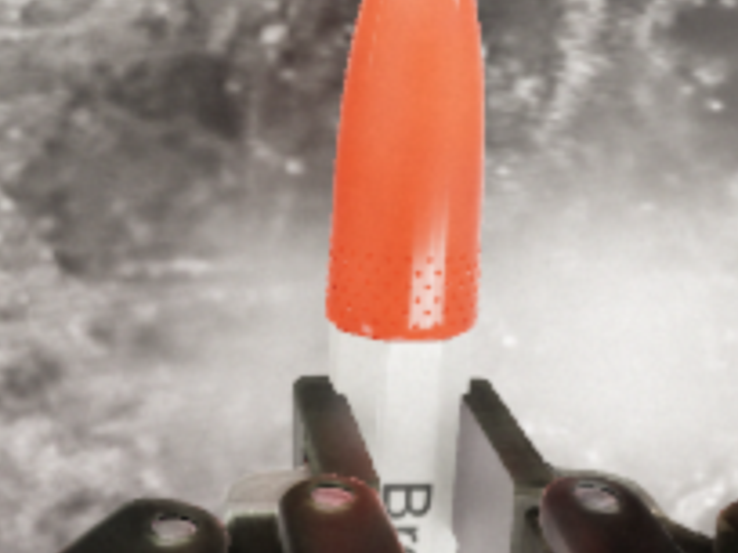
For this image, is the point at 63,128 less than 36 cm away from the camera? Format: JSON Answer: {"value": true}
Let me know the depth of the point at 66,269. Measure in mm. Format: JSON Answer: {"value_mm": 189}
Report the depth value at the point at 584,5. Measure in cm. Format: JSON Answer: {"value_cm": 19.2}
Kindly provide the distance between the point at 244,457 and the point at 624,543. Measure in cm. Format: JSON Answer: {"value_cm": 10.1}
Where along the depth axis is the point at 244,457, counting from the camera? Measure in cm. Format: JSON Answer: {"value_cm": 20.6}
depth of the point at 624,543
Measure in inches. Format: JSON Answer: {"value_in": 4.7}
